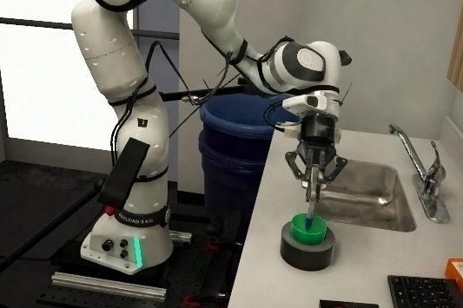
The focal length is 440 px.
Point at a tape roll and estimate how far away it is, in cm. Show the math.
Pixel: (316, 255)
Opposite edges: (280, 242), (333, 251)
Apparent size = √((333 − 280)² + (251 − 242)²) = 54 px
True size ≈ 11.4 cm
Depth = focal length × true size / apparent size = 440 × 11.4 / 54 = 92.9 cm
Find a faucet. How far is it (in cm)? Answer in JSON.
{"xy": [418, 165], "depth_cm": 126.3}
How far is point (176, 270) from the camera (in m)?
1.077
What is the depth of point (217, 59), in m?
2.325
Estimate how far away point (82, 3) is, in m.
0.852
